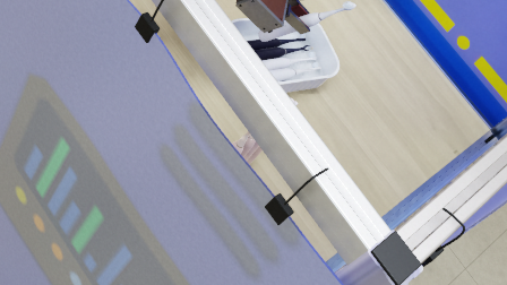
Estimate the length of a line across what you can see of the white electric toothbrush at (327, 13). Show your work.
Physical size ≈ 10.8 cm
Endpoints: (303, 22), (356, 4)
Size in the image = √((356 - 303)² + (22 - 4)²) = 56 px
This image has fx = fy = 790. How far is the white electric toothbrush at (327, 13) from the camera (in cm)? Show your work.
Depth = focal length · physical size / size in the image = 790 · 10.8 / 56 = 152.4 cm
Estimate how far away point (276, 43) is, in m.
1.665
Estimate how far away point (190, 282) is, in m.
0.708
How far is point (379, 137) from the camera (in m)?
1.690
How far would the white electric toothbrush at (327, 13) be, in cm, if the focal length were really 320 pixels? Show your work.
Depth = focal length · physical size / size in the image = 320 · 10.8 / 56 = 61.7 cm
